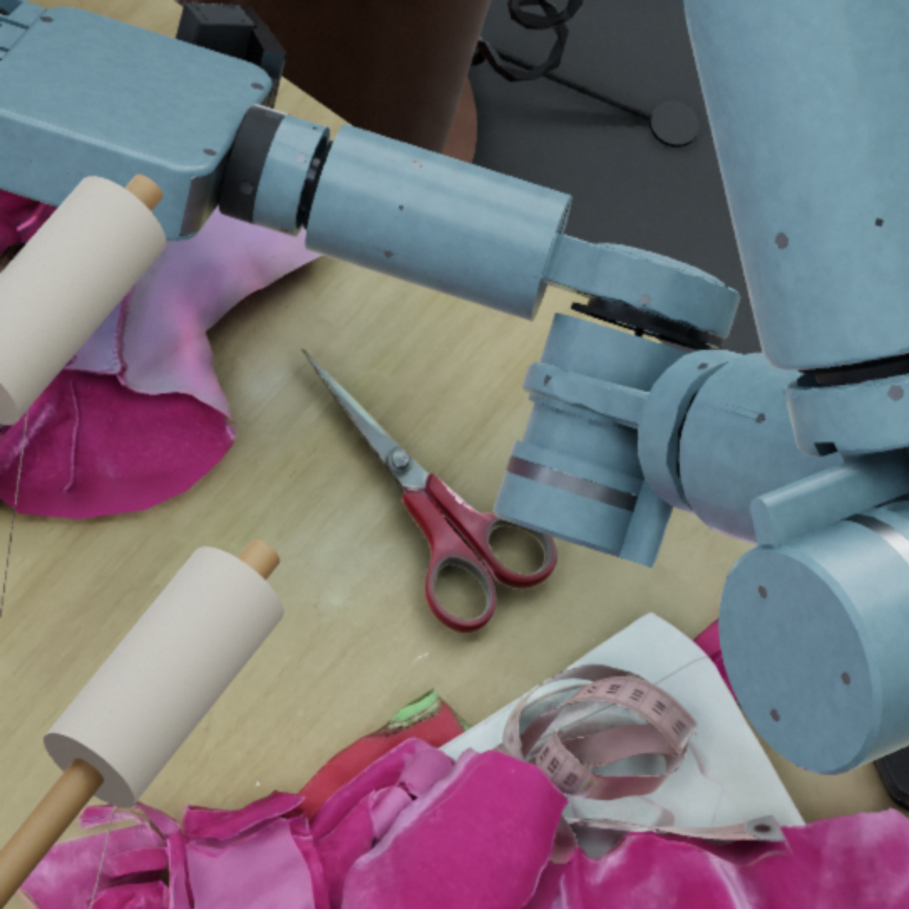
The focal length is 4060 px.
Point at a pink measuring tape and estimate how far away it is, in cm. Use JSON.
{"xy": [585, 755], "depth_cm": 160.1}
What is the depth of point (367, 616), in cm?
161.4
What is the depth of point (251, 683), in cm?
159.4
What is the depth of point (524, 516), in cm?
145.9
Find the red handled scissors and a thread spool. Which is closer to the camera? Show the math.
Red handled scissors: pixel (427, 498), depth ≈ 163.0 cm
Thread spool: pixel (104, 255), depth ≈ 90.1 cm
Depths: 90.1 < 163.0
Answer: thread spool
